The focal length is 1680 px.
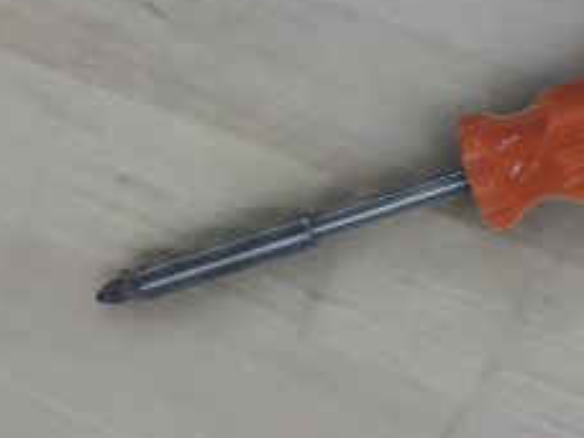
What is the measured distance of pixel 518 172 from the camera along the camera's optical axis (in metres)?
0.404

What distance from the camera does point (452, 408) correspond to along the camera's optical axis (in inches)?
16.88

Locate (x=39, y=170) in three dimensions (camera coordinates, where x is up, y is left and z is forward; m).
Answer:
(0.013, 0.067, 0.455)

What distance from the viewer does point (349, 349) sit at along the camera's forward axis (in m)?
0.435

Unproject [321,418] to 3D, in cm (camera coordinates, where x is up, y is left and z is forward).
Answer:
(-5.1, -0.8, 43.5)

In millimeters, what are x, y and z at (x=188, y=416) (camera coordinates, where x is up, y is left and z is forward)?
(-51, 26, 442)

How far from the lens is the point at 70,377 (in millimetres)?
449

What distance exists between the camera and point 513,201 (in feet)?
1.335

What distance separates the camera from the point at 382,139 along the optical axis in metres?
0.438

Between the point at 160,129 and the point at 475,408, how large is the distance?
111 mm

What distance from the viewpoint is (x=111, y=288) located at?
1.445 ft

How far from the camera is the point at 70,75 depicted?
45.5 centimetres

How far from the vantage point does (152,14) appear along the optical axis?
0.452 m
